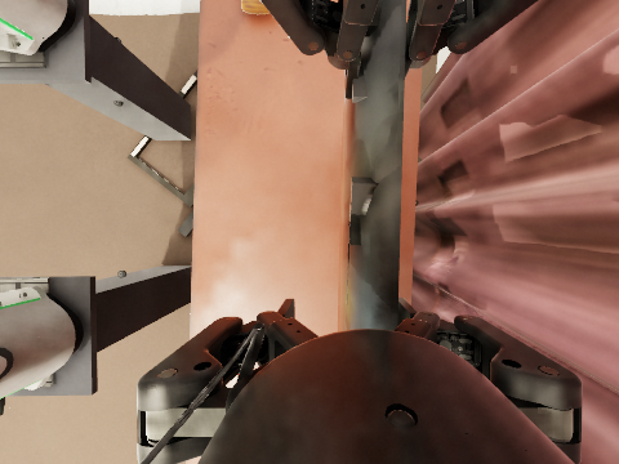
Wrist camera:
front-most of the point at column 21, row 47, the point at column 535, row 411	the point at column 535, row 411
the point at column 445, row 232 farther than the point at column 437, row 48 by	397 mm
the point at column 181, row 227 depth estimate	987 mm
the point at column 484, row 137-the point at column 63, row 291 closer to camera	the point at column 484, row 137
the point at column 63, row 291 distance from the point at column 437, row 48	707 mm
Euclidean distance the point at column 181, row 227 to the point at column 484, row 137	982 mm
